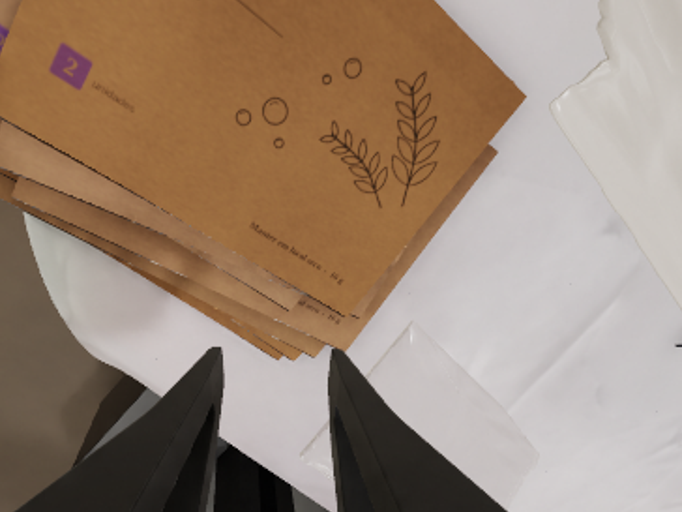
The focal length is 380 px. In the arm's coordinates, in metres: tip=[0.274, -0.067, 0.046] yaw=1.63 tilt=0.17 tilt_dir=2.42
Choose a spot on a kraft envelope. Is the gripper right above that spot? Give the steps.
Kraft envelope: at (184, 44)
Where the gripper would land: (262, 261)
Error right in the picture ≈ -0.028 m
Error up in the picture ≈ 0.086 m
Picture right, in the arm's axes = (cos(yaw), sin(yaw)) = (cos(1.63), sin(1.63)) = (-0.059, 0.998)
Picture up, in the arm's axes = (-sin(yaw), cos(yaw)) = (-0.998, -0.059)
Move = error right * picture right + error up * picture up = -0.028 * (-0.059, 0.998) + 0.086 * (-0.998, -0.059) = (-0.084, -0.033) m
New position = tip + move = (0.274, -0.067) + (-0.084, -0.033) = (0.190, -0.100) m
Distance to move = sqrt((-0.084)^2 + (-0.033)^2) = 0.090 m
Lined up (within 0.02 m)? 0.090 >= 0.02, so no
